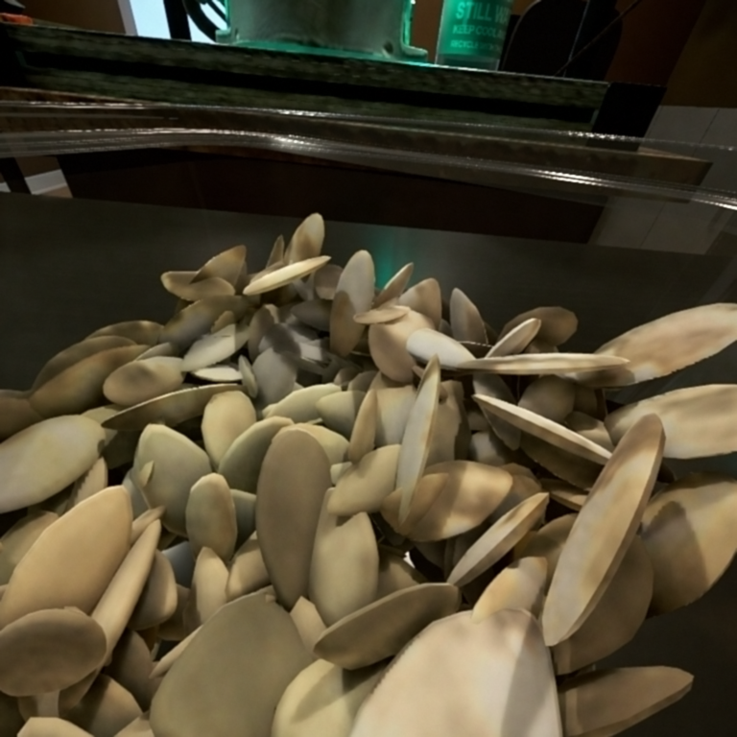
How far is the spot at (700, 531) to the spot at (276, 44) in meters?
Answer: ~0.358 meters
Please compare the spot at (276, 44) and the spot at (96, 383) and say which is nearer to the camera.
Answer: The spot at (96, 383)
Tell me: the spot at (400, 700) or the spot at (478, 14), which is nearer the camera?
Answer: The spot at (400, 700)
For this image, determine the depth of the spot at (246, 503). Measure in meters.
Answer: ~0.056 meters
